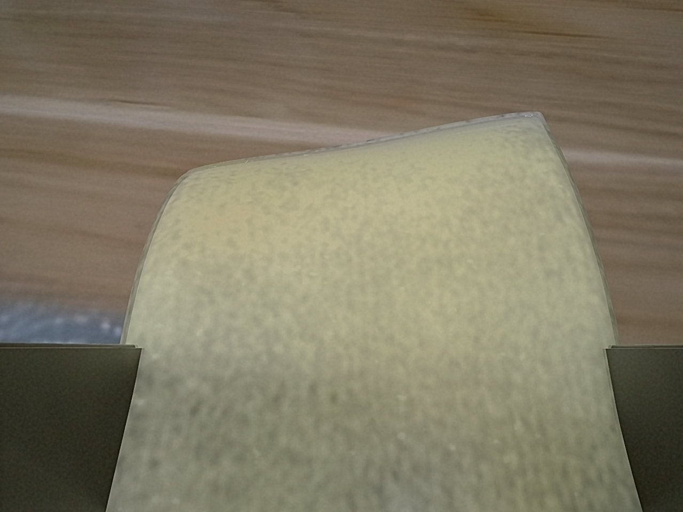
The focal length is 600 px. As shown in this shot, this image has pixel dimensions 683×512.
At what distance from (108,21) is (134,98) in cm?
6.3

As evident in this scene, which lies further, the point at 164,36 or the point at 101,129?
the point at 164,36

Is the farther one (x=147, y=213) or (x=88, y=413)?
(x=147, y=213)

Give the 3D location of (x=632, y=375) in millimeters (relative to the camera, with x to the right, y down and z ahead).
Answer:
(37, 15, 76)

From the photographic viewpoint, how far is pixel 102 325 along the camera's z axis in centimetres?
17.7

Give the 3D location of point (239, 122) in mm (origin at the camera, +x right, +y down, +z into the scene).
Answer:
(-40, -53, 234)

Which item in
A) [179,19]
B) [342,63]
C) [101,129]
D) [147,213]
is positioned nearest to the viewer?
[147,213]

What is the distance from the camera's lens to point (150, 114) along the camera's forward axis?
237 mm

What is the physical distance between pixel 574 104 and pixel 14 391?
237mm

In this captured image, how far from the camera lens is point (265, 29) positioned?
27.5 centimetres

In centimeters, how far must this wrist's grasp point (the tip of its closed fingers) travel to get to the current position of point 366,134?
15.1

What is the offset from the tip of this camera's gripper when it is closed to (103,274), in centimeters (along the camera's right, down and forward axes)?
(-7.9, -1.2, 9.4)

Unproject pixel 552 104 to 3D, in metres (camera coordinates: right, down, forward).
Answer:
(0.085, -0.061, 0.241)

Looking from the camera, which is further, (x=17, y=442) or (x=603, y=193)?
(x=603, y=193)

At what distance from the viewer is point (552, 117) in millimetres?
236

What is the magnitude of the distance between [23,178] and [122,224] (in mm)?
47

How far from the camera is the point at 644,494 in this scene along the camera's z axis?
0.074 metres

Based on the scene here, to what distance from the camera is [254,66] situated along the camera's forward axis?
0.257 metres

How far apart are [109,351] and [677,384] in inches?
2.53

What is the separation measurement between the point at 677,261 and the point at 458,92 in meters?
0.106

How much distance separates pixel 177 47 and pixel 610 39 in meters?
0.195

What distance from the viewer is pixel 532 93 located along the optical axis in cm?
24.5

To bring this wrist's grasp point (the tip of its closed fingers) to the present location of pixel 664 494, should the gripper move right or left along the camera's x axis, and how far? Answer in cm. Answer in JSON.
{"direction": "right", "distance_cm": 3.4}

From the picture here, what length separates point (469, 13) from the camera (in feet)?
0.929

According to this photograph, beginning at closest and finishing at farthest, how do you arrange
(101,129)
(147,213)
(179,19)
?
(147,213), (101,129), (179,19)

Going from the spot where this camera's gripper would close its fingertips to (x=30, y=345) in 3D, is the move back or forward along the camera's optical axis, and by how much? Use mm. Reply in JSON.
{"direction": "back", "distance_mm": 39}

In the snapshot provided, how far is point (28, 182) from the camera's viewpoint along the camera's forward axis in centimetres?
21.4
